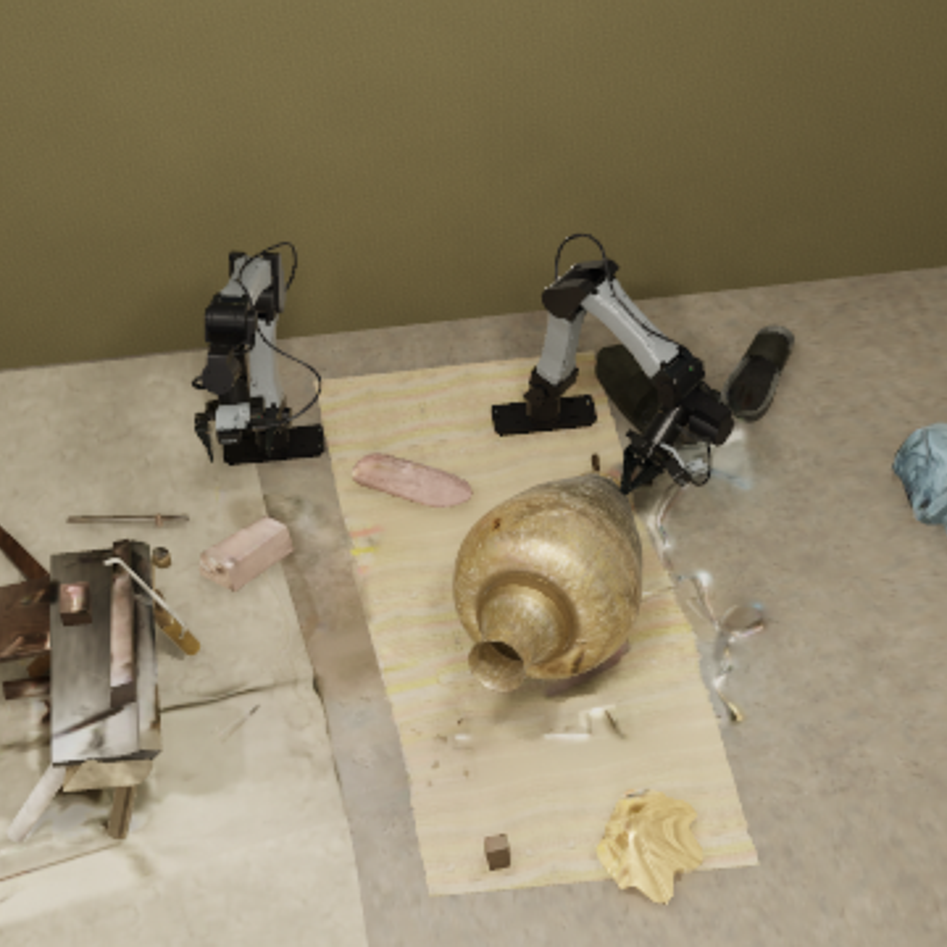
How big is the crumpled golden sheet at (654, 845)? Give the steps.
Actual span ~ 16.5 cm
Edges: (605, 824), (702, 865)
Span in pixels = sqrt((702 - 605)**2 + (865 - 824)**2) = 105 px
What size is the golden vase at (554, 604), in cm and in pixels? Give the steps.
Actual span ~ 32.2 cm
Edges: (527, 489), (572, 676)
Span in pixels = sqrt((572 - 527)**2 + (676 - 489)**2) = 192 px
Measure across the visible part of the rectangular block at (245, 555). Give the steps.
Actual span ~ 17.5 cm
Edges: (206, 578), (287, 531)
Span in pixels = sqrt((287 - 206)**2 + (578 - 531)**2) = 94 px
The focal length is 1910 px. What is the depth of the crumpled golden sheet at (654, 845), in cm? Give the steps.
Distance from the camera = focal length * actual span / span in pixels = 1910 * 16.5 / 105 = 300.1 cm
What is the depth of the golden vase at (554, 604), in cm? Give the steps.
Distance from the camera = focal length * actual span / span in pixels = 1910 * 32.2 / 192 = 320.3 cm
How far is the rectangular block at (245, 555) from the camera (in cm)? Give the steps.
Distance from the camera = focal length * actual span / span in pixels = 1910 * 17.5 / 94 = 355.6 cm
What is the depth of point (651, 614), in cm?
341.5
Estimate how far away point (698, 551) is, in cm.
349.8
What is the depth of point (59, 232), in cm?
369.9
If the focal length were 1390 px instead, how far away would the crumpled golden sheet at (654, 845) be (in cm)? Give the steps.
Distance from the camera = focal length * actual span / span in pixels = 1390 * 16.5 / 105 = 218.4 cm
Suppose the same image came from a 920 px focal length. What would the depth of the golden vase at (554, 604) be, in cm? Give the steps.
Distance from the camera = focal length * actual span / span in pixels = 920 * 32.2 / 192 = 154.3 cm
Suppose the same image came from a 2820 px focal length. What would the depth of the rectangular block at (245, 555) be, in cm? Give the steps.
Distance from the camera = focal length * actual span / span in pixels = 2820 * 17.5 / 94 = 525.0 cm
